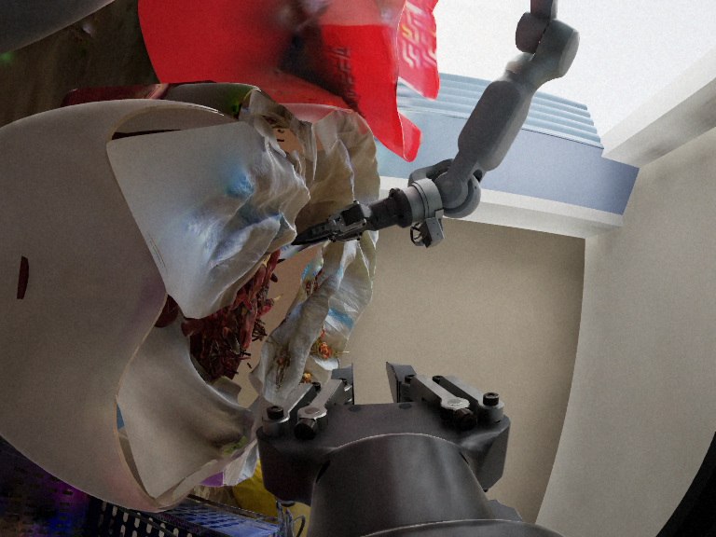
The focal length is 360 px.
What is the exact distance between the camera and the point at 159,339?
306 millimetres

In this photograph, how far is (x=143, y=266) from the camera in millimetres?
174

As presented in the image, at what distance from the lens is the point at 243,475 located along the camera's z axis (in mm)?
368

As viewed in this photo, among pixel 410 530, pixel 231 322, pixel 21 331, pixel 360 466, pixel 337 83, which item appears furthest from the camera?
pixel 337 83

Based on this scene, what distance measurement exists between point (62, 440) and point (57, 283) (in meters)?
0.109

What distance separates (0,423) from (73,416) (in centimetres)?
6.7

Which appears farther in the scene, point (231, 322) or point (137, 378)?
point (231, 322)

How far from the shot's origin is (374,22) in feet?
1.656

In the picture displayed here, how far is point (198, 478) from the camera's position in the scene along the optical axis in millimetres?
166

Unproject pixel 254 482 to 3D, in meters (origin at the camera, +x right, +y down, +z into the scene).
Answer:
(-0.426, 0.877, 1.234)

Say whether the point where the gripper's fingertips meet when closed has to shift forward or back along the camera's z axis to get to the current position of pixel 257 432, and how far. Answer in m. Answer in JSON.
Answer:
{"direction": "back", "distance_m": 0.118}

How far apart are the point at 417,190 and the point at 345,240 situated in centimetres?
14.7

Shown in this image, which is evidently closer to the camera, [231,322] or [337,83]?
[231,322]

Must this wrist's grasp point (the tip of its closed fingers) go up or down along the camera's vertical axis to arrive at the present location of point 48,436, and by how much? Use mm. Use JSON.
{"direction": "down", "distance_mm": 24}

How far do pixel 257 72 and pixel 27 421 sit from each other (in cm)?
68.5

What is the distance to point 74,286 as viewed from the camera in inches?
7.01

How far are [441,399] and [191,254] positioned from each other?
0.178m

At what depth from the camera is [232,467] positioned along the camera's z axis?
297 millimetres

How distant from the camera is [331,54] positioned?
23.13 inches

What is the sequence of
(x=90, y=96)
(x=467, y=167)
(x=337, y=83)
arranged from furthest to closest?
(x=337, y=83) → (x=467, y=167) → (x=90, y=96)

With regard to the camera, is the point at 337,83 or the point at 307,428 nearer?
the point at 307,428

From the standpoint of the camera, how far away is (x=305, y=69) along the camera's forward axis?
24.72 inches

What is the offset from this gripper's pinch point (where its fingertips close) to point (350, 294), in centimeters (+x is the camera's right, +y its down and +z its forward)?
(-2.5, -0.9, 54.5)

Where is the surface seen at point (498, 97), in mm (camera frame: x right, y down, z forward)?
(236, -288, 520)

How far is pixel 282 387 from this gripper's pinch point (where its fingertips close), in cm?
30.1

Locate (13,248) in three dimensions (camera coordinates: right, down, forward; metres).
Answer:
(-0.264, -0.015, 0.181)

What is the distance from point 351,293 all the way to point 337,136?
0.343 m
